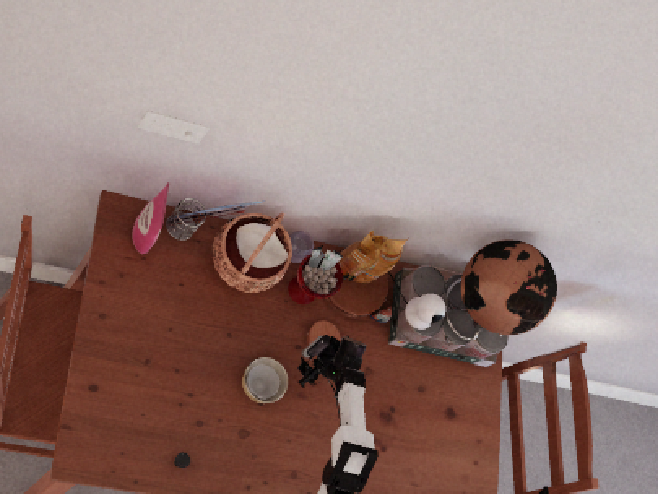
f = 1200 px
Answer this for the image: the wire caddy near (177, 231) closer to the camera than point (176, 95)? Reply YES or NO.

NO

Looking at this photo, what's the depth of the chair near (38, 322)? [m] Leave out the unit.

3.23

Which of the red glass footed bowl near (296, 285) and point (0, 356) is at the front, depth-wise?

point (0, 356)

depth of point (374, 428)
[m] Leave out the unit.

3.17

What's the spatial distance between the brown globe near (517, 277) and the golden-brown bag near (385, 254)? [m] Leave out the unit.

0.34

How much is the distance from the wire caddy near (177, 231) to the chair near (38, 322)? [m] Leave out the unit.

0.46

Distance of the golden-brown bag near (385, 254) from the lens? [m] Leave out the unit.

3.09

